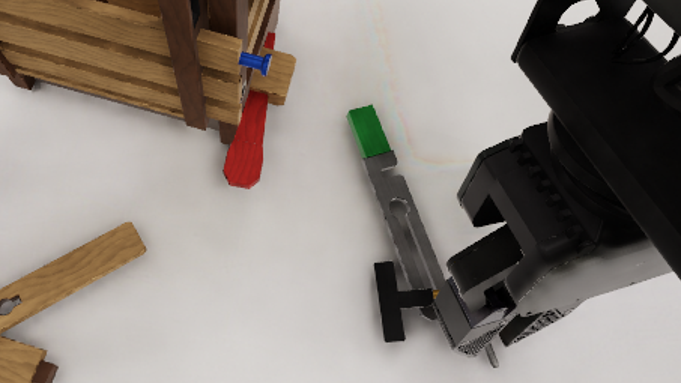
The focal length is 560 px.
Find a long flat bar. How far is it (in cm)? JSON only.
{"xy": [372, 126], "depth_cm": 37.2}
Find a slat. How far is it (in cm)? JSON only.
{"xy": [11, 362], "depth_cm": 31.0}
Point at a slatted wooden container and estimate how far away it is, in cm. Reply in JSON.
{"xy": [72, 2], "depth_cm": 24.1}
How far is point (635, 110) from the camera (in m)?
0.175
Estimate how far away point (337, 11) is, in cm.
41.8
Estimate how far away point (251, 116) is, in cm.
34.4
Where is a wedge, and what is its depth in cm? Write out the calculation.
Position in the image: (244, 149)
Edges: (238, 187), (258, 91)
Size in pixels = √((258 − 238)² + (187 − 91)²) = 98 px
True size ≈ 6.2 cm
Distance from the camera = focal length × true size / size in pixels = 560 × 6.2 / 98 = 35.4 cm
